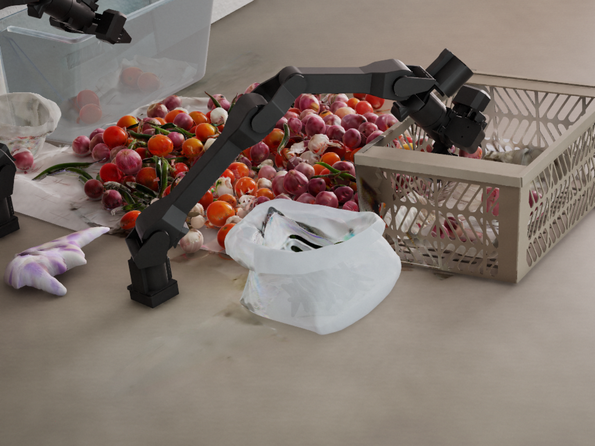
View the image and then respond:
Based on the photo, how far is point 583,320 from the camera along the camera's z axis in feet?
8.295

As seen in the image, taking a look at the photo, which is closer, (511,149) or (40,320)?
(40,320)

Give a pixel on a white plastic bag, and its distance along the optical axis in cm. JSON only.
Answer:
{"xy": [357, 275], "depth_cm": 259.7}

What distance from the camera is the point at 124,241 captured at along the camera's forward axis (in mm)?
2957

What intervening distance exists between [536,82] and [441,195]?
10.75 inches

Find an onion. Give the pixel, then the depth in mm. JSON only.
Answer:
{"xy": [127, 163], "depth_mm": 3129}

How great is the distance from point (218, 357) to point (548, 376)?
1.735 ft

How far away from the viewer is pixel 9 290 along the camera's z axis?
282.9 cm

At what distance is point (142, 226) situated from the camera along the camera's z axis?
2.671m

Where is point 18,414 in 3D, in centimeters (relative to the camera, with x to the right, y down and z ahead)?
(-43.4, 29.7, 245.3)

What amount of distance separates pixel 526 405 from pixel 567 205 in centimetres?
54.2

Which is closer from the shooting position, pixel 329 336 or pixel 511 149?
pixel 329 336

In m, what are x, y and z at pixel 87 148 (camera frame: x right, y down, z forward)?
(-0.443, -0.156, 3.330)

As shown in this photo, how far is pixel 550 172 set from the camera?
2.654m

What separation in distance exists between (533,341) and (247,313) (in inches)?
19.29

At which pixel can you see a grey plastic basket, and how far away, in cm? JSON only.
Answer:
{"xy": [485, 175], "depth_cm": 258.0}

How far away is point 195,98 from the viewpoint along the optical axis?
11.520 feet

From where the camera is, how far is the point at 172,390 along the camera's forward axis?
2.468 metres

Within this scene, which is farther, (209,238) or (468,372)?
(209,238)

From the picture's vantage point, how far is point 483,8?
3.912 metres
